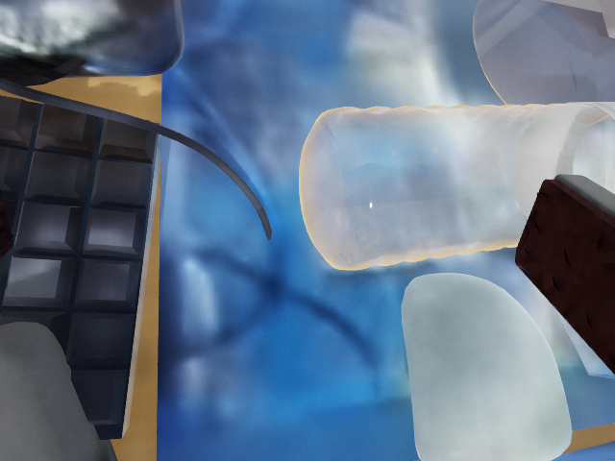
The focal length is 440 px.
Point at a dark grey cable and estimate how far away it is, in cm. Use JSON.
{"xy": [94, 111], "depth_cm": 14.6}
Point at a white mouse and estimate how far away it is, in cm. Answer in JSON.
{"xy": [490, 415], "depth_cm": 14.3}
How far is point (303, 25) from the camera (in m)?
0.22
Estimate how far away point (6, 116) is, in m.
0.15
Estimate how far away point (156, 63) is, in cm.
16.3
